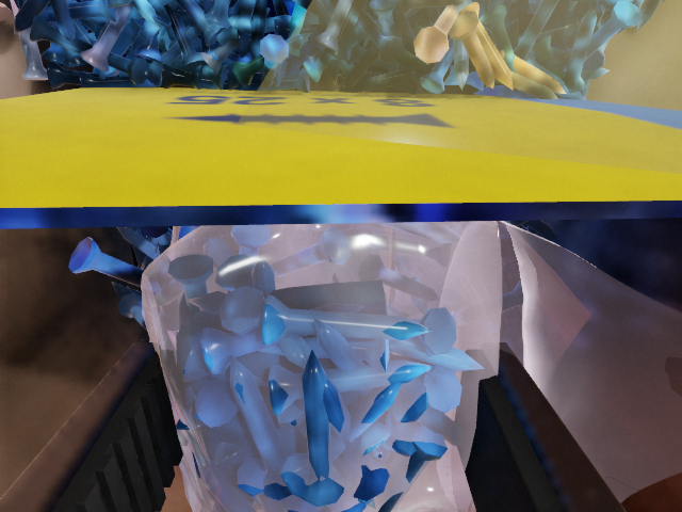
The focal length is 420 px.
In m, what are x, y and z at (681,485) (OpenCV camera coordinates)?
(0.074, 0.050, 0.092)

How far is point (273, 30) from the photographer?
11.6cm

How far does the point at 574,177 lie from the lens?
4.2cm

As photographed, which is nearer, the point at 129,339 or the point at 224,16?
the point at 224,16

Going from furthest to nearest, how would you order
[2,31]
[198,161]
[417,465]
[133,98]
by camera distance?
[2,31]
[133,98]
[417,465]
[198,161]

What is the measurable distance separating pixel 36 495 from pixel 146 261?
0.09 metres

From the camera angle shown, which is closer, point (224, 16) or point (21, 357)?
point (21, 357)

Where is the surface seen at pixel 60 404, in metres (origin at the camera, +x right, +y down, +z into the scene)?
(-0.068, 0.036, 0.102)

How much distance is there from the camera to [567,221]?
12.9cm

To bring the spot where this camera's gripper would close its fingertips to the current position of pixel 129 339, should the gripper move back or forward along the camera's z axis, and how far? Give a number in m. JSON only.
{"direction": "forward", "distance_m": 0.062}

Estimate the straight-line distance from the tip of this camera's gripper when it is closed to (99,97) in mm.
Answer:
78

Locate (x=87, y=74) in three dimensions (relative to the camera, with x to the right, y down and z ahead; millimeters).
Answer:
(-70, -50, 117)

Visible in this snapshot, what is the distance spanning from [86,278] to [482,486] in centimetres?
10.7

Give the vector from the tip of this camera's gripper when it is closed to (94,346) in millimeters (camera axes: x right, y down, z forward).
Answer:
(-66, 2, 39)

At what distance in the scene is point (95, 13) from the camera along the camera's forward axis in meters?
0.11

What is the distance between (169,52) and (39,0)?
0.100ft

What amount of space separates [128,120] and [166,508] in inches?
3.89

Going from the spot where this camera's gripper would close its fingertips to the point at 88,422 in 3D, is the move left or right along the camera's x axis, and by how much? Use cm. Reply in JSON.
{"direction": "left", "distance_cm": 3.0}

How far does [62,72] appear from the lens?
117 mm

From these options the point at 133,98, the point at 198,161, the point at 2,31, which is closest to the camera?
the point at 198,161

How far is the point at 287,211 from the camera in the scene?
33 millimetres

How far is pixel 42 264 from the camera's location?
9.5 cm

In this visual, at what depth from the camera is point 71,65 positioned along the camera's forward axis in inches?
4.52

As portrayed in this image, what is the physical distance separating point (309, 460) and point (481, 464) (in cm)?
2.6

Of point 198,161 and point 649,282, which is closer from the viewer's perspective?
point 198,161

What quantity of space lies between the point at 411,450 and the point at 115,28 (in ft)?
0.40

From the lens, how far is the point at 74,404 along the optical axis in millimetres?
109
